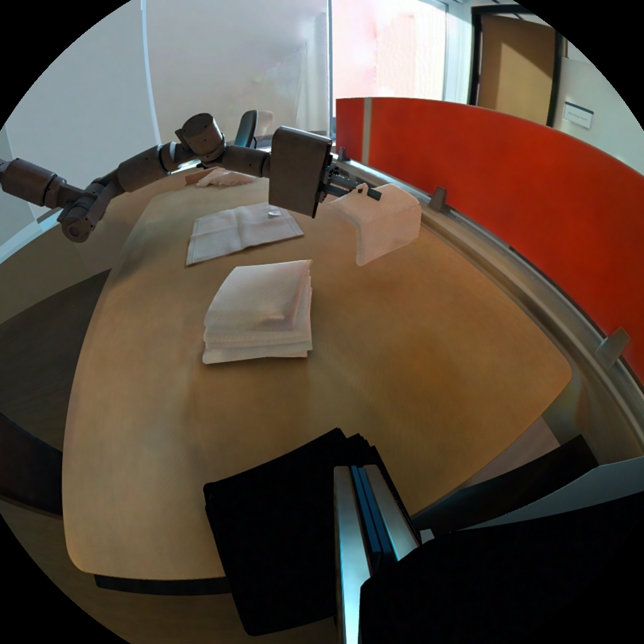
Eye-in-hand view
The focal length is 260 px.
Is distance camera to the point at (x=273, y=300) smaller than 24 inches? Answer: Yes
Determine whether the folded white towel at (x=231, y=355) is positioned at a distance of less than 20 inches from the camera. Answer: Yes
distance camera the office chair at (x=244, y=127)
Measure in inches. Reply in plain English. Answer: The range from the camera to the office chair at (x=244, y=127) is 51.9 inches.
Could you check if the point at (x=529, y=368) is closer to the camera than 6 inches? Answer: No
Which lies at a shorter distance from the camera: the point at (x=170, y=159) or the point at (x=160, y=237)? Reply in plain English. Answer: Of the point at (x=170, y=159) and the point at (x=160, y=237), the shallower in depth is the point at (x=170, y=159).
